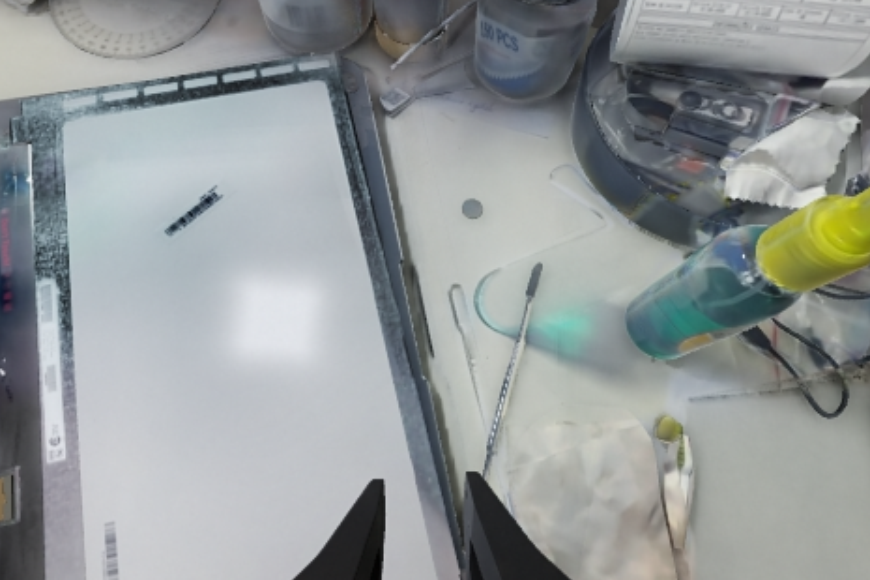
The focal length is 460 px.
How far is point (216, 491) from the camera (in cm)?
23.2
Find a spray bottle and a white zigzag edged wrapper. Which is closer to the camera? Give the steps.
Spray bottle: at (726, 264), depth: about 19.8 cm
White zigzag edged wrapper: at (777, 161), depth: about 23.9 cm
Compare the depths: 19.8 < 23.9
Closer to the camera: spray bottle
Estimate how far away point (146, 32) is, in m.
0.330
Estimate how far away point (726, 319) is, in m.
0.209
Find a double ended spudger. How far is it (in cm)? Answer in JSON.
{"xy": [528, 292], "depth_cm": 28.4}
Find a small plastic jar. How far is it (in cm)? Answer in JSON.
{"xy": [519, 47], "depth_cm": 28.5}
